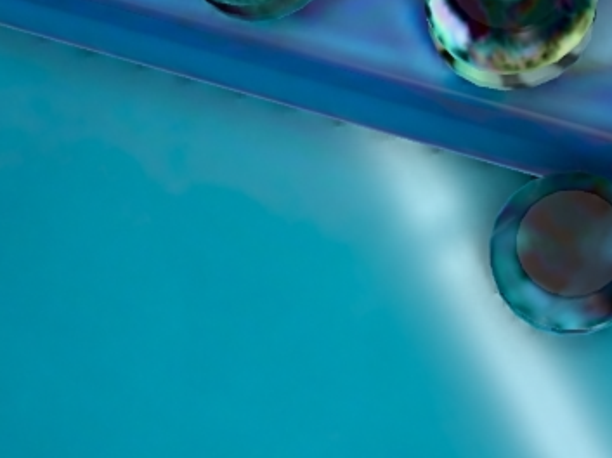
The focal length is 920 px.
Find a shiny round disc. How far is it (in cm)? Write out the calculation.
Location: (581, 278)
Edge pixels: (565, 171), (577, 334)
Apparent size = √((577 − 565)² + (334 − 171)²) = 163 px
Physical size ≈ 2.3 cm
Distance = focal length × physical size / apparent size = 920 × 2.3 / 163 = 13.0 cm
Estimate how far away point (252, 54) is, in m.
0.13
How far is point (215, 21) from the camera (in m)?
0.13
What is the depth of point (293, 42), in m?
0.13
